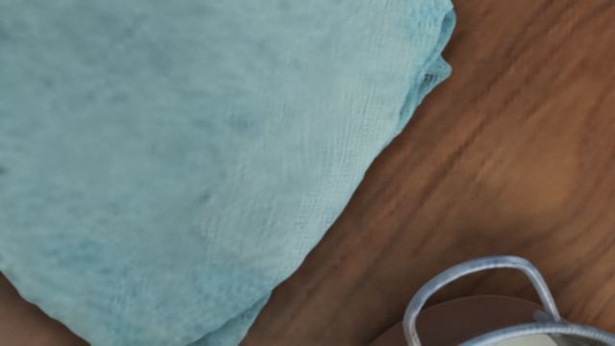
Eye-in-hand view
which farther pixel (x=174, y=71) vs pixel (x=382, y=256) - Pixel (x=382, y=256)
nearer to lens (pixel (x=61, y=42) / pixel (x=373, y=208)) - Pixel (x=61, y=42)
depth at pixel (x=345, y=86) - 0.131 metres
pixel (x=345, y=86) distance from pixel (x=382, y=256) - 0.048 metres
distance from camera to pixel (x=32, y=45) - 0.116 metres
